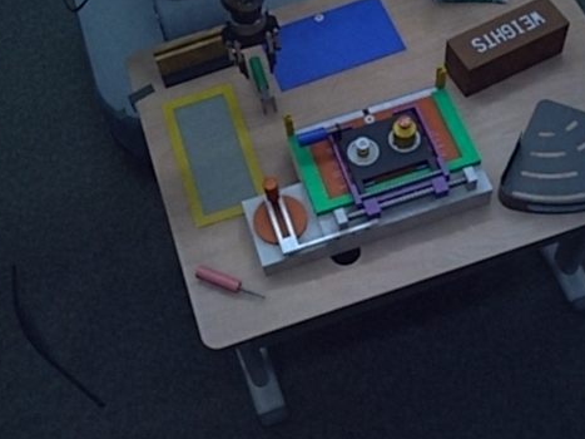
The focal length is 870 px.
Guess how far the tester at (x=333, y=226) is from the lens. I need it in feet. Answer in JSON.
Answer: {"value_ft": 4.3}
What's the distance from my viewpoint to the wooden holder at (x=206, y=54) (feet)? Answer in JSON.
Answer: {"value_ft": 5.0}
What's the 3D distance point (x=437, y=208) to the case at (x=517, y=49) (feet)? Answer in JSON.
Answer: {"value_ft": 1.0}
